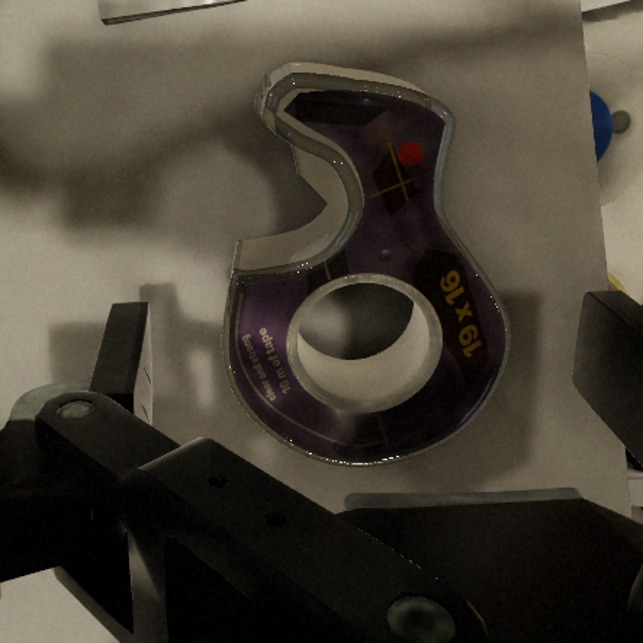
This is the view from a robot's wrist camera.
(1) Point (3, 259) is on the left or the right of the end effector?
Solution: Left, that's it.
(2) How much farther forward along the tool axis is point (3, 259) than the fingertips (centimeters)?
Solution: Around 1.3 cm to go.
